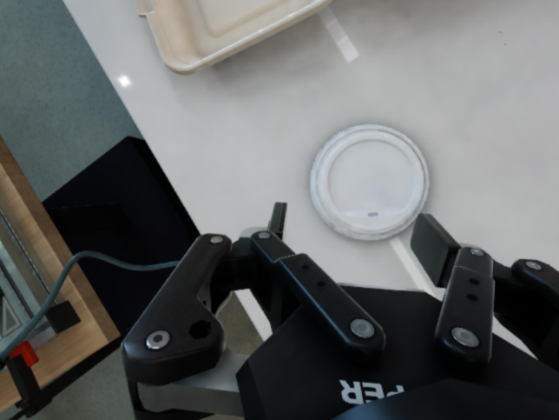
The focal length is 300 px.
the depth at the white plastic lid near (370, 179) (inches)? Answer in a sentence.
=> The white plastic lid near (370, 179) lies at roughly 8.7 inches from the camera.
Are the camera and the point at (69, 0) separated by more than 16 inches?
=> Nope.
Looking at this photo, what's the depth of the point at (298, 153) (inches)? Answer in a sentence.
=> Measured from the camera, the point at (298, 153) is 9.7 inches away.
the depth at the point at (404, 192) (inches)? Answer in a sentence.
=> The z-distance from the camera to the point at (404, 192) is 8.5 inches.
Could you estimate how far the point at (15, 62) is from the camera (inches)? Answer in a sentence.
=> In camera coordinates, the point at (15, 62) has a depth of 50.2 inches.
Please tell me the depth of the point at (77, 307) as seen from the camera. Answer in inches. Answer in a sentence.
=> Measured from the camera, the point at (77, 307) is 17.0 inches away.
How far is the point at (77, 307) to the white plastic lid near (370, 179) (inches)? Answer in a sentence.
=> The point at (77, 307) and the white plastic lid near (370, 179) are 17.4 inches apart.
